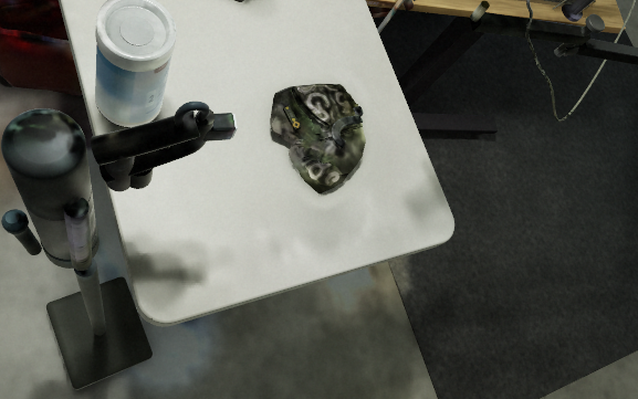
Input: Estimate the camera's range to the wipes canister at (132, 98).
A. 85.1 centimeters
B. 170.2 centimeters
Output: A
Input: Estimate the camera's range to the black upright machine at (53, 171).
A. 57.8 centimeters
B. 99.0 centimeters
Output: A
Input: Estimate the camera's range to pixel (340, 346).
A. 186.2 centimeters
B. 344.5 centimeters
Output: A
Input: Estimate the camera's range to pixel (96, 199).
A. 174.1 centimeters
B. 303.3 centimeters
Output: A
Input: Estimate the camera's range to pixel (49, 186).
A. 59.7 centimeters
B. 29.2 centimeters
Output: A
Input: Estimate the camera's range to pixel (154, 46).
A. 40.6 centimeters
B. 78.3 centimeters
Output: B
